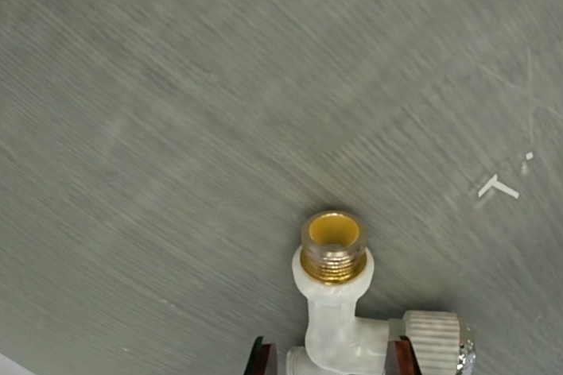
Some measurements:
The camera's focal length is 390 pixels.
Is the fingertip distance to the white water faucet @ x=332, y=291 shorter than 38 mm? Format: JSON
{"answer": true}
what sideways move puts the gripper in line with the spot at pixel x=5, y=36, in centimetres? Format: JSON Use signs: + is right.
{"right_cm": -10.7}
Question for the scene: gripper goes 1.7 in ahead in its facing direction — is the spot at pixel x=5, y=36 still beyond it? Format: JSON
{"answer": false}
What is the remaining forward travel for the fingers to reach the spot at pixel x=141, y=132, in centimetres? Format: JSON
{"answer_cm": 2.7}
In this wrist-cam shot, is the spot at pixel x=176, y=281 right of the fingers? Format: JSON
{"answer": false}
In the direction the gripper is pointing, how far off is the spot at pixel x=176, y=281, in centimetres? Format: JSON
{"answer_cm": 4.1}
